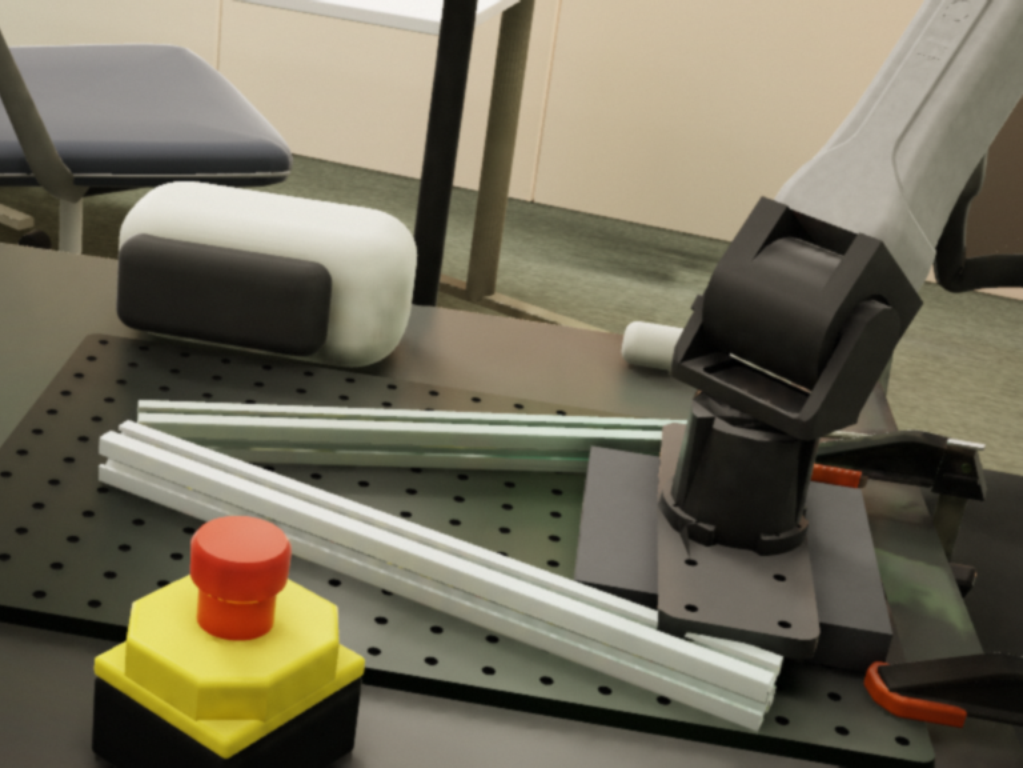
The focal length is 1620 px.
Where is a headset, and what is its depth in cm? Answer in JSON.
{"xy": [333, 304], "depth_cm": 96.3}
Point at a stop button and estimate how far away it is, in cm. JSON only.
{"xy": [232, 642], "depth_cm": 61.0}
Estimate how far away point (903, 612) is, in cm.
80.2
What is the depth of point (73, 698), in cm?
67.4
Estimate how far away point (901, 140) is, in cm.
73.1
